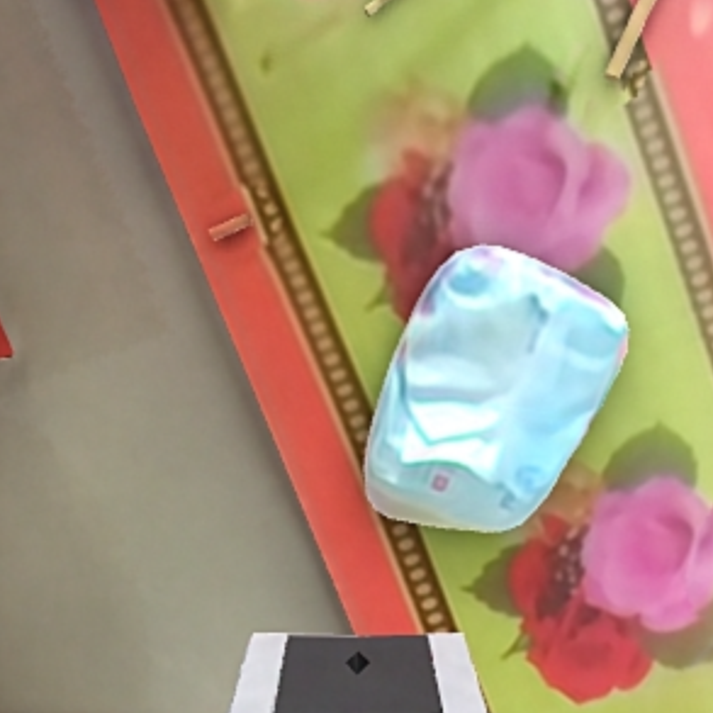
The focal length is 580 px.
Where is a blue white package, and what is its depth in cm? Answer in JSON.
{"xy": [514, 361], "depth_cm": 30.7}
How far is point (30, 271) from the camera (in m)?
0.342
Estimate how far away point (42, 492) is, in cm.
35.7
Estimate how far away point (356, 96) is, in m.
0.330
